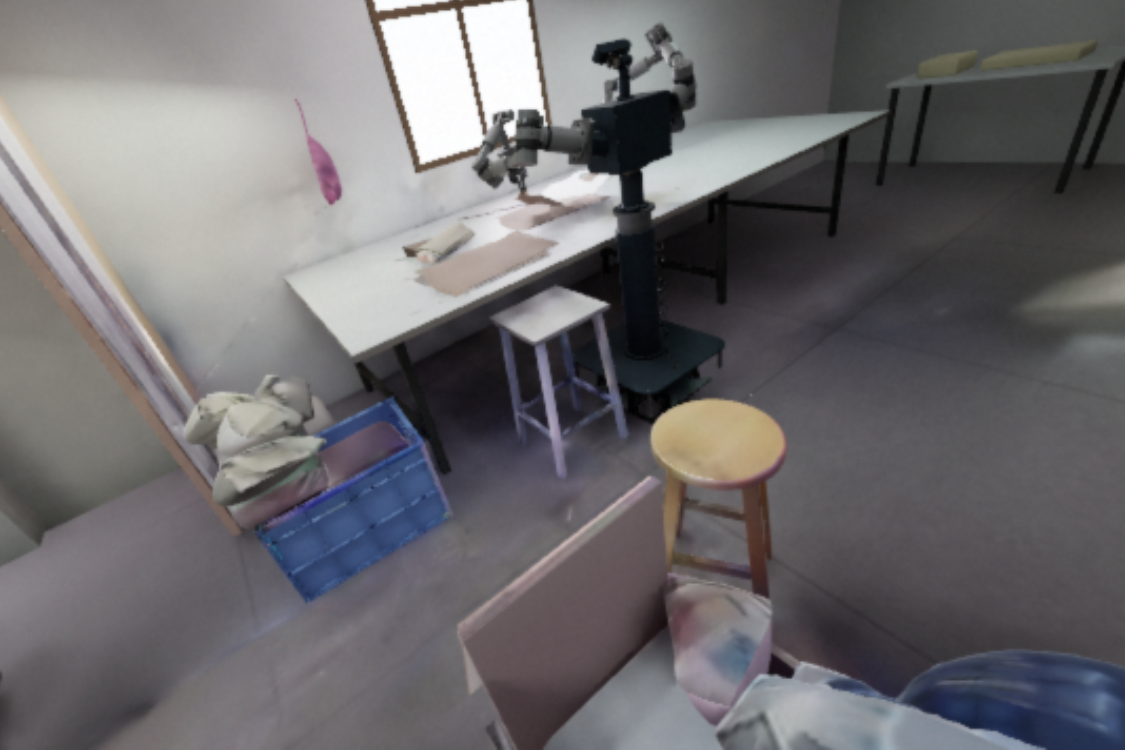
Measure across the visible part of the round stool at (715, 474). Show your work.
Real size ≈ 47.0 cm
Edges: (705, 570), (723, 400)
Apparent size = √((723 - 705)² + (570 - 400)²) = 171 px
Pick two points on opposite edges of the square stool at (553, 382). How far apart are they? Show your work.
Real size ≈ 44.1 cm
Edges: (511, 393), (613, 368)
Apparent size = √((613 - 511)² + (393 - 368)²) = 105 px
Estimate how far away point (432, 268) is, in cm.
206.3
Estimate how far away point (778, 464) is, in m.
1.10
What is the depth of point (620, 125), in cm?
163.9
